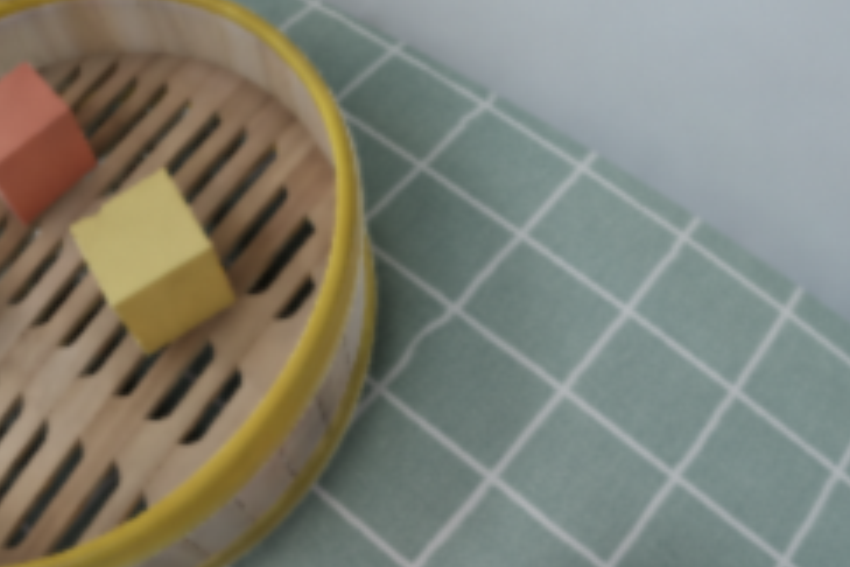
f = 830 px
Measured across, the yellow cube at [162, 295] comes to 3.2 centimetres.
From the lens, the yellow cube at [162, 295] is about 23.1 centimetres away.
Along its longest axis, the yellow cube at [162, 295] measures 4.5 centimetres.
